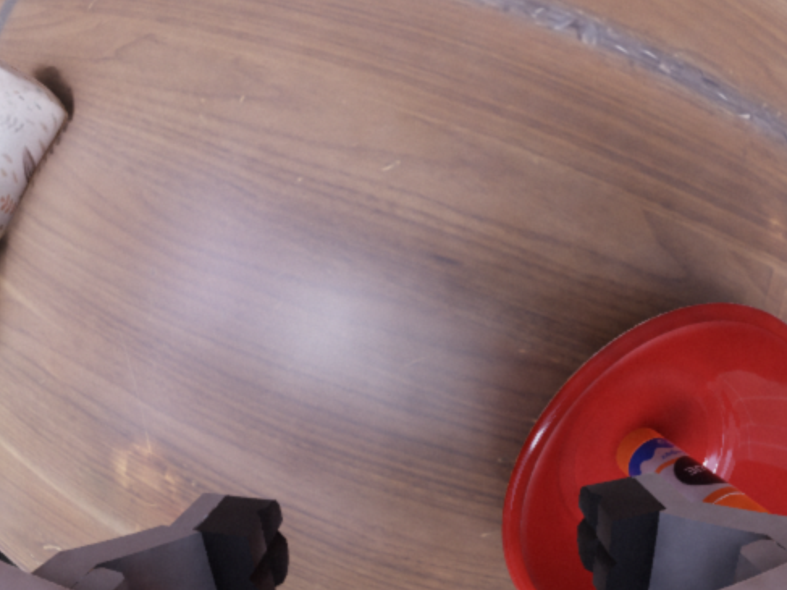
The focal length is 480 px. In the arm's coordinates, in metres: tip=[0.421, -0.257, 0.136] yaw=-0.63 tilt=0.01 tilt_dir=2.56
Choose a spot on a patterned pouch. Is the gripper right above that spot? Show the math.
Patterned pouch: pixel (8, 107)
Going straight down, the gripper lands at: (430, 377)
Gap right in the picture ≈ -0.220 m
Gap up in the picture ≈ 0.143 m
Picture right, in the arm's axes = (cos(yaw), sin(yaw)) = (cos(-0.63), sin(-0.63)) = (0.808, -0.589)
Picture up, in the arm's axes = (-sin(yaw), cos(yaw)) = (0.589, 0.808)
Move = gap right · picture right + gap up · picture up = -0.220 · (0.808, -0.589) + 0.143 · (0.589, 0.808) = (-0.094, 0.245) m
Goal = tip + move = (0.421, -0.257) + (-0.094, 0.245) = (0.327, -0.012) m
Distance to move = √((-0.094)² + 0.245²) = 0.262 m
Lined up (within 0.02 m)? 0.262 ≥ 0.02, so no
